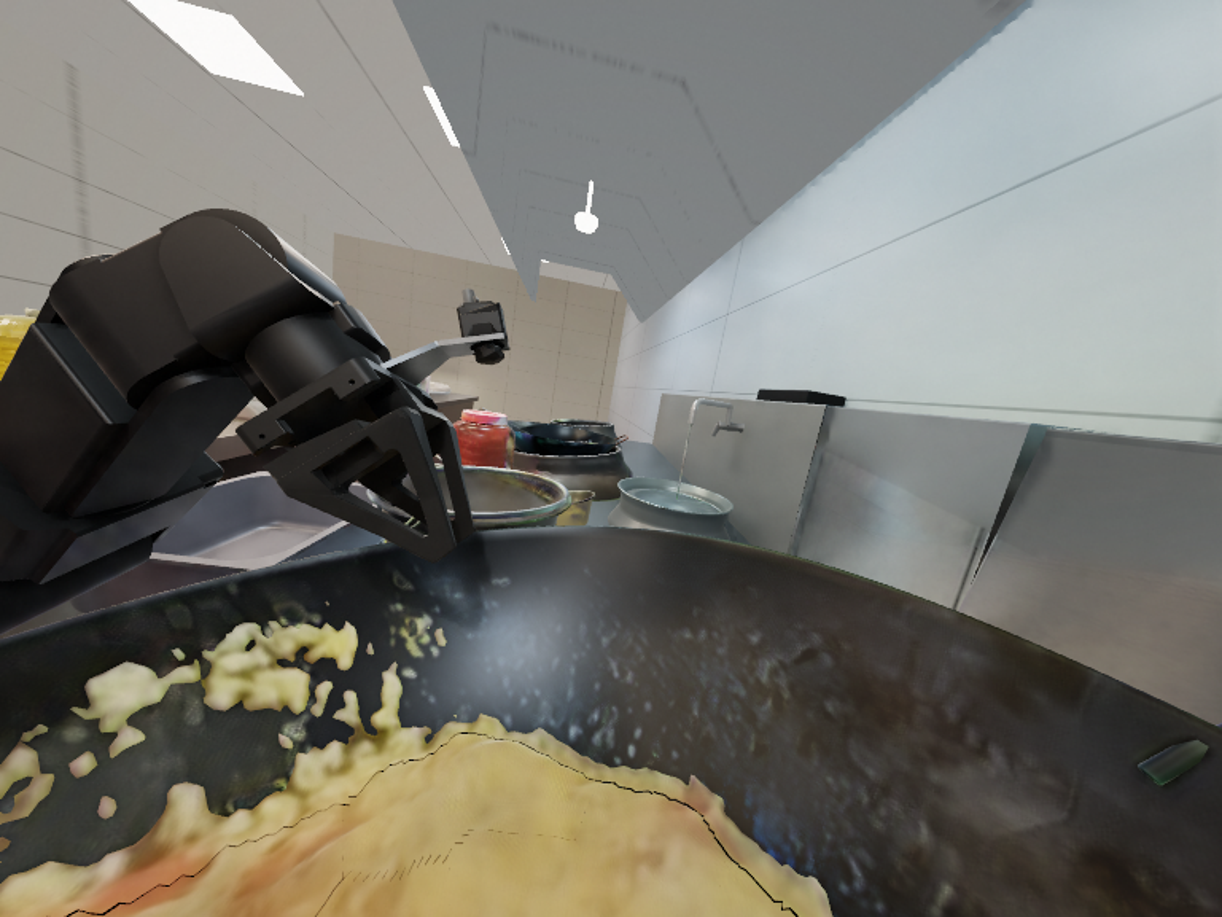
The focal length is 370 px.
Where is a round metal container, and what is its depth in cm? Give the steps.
Pixel: (705, 500)
Opposite edges: (619, 482), (731, 510)
Span in pixels = √((731 − 619)² + (510 − 482)²) = 115 px
Real span ≈ 34.6 cm
Distance from the camera = focal length × real span / span in pixels = 370 × 34.6 / 115 = 111.3 cm
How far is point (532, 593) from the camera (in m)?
0.332
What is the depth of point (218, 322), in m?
0.178
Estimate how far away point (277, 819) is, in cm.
20.9
